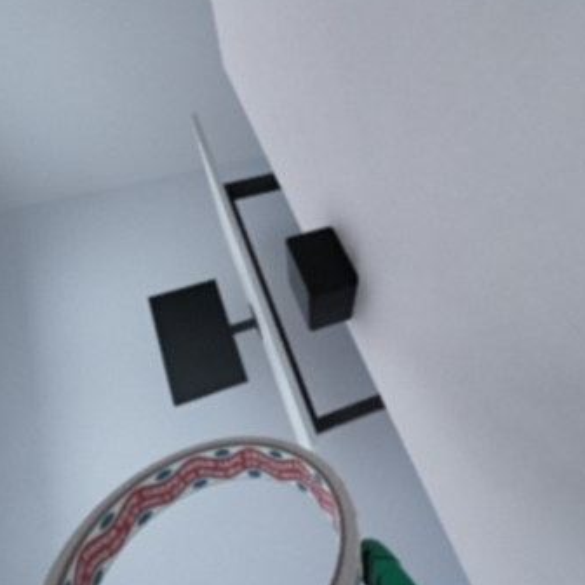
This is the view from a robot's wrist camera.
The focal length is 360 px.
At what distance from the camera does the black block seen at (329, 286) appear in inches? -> 7.6
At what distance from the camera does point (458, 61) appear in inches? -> 3.6
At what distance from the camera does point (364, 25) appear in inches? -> 5.1
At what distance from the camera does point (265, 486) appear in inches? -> 70.4
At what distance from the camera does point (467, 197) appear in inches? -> 3.8
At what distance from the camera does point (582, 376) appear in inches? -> 2.8
